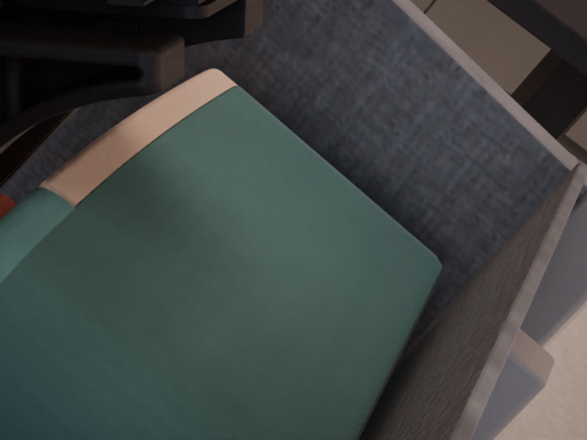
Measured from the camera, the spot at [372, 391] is 44 cm away.
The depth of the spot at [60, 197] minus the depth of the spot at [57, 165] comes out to -23 cm.
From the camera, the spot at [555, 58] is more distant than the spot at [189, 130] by 151 cm.
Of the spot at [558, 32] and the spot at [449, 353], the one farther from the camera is the spot at [558, 32].
